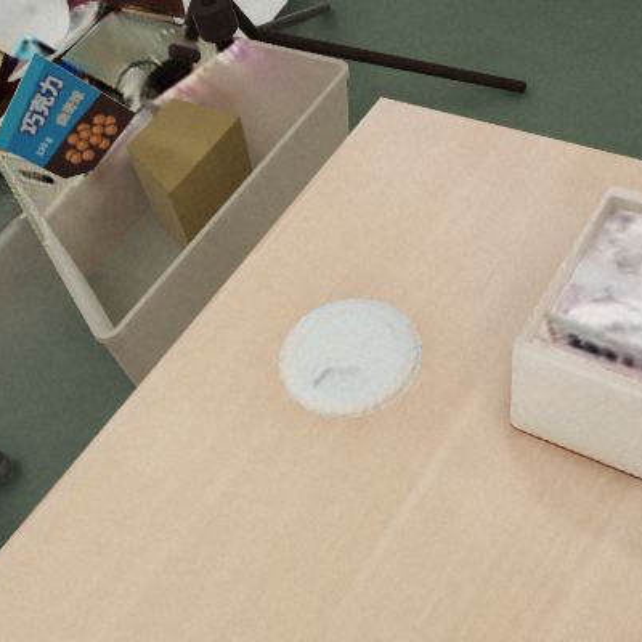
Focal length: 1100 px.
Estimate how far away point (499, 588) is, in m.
0.485
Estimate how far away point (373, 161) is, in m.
0.666
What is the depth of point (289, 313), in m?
0.607
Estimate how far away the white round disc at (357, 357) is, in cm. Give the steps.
Physical size: about 7.5 cm
Edge pixels: (279, 357), (421, 357)
Apparent size = 421 - 279 = 142 px
Distance = focal length * physical size / apparent size = 1100 * 7.5 / 142 = 58.1 cm
